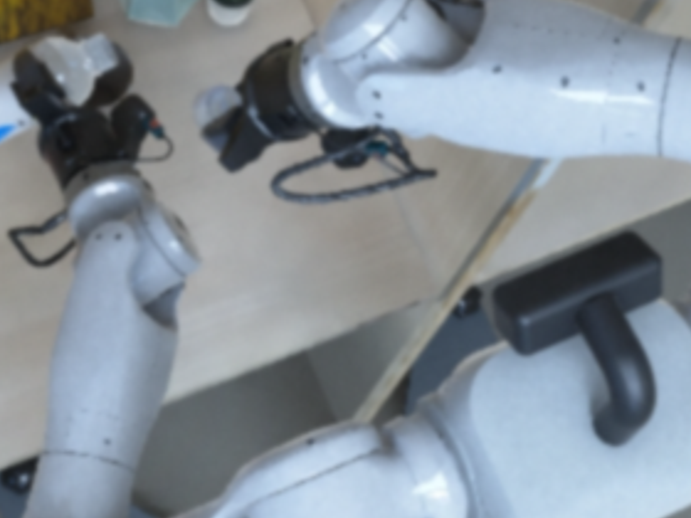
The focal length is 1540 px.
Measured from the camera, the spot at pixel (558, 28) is 1028mm away.
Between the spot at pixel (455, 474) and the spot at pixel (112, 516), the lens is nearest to the spot at pixel (455, 474).
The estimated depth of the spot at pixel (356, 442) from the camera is 1121mm.
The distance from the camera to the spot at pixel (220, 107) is 1283mm.
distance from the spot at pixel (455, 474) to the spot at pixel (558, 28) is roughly 338mm
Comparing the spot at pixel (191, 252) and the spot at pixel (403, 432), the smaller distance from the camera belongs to the spot at pixel (403, 432).
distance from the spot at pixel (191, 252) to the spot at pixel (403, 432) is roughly 344mm
